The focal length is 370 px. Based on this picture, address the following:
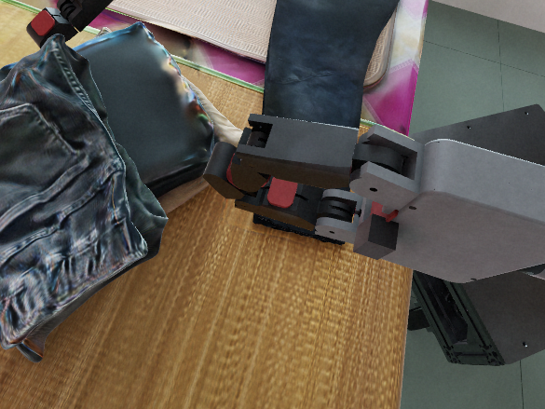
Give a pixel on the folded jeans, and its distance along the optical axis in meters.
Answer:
[63,204], 0.412 meters

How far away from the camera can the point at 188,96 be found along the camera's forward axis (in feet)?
1.744

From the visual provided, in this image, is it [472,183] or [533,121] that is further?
[533,121]

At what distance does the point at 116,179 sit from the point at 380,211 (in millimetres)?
268

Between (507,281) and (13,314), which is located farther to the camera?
(507,281)

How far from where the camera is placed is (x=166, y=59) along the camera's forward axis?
1.830ft

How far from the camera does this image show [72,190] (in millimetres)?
417

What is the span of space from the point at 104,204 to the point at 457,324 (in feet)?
2.925

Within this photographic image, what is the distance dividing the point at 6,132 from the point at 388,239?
451mm

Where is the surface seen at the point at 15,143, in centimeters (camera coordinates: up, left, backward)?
(7.6, 32.2, -42.5)

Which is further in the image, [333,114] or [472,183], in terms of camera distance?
[333,114]

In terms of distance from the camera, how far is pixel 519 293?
34.89 inches

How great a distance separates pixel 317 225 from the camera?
1.291 ft

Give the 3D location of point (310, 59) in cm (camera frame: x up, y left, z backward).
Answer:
(27.9, -7.3, -68.5)

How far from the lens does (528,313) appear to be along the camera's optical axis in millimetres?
874

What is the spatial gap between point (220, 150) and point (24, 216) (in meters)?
0.255

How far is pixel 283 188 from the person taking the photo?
38.9cm

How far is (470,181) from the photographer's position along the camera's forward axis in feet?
0.865
